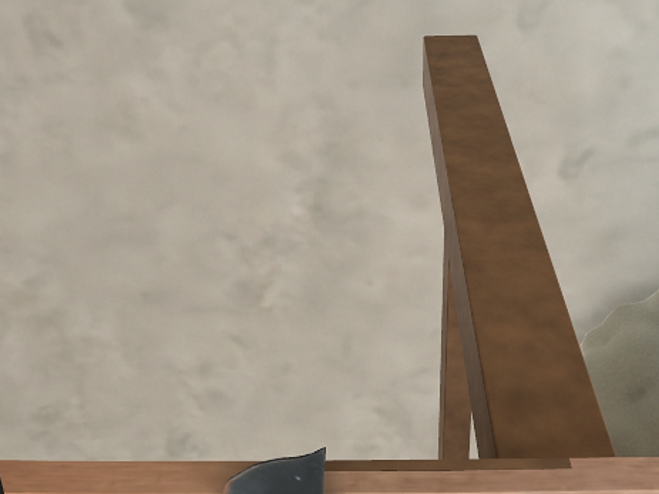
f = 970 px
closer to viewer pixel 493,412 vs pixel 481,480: Pixel 481,480
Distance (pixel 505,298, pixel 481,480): 210 mm
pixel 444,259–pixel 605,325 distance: 293 mm
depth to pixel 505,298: 567 mm
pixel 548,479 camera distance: 369 mm
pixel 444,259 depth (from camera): 941 mm
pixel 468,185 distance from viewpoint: 697 mm
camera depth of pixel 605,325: 1128 mm
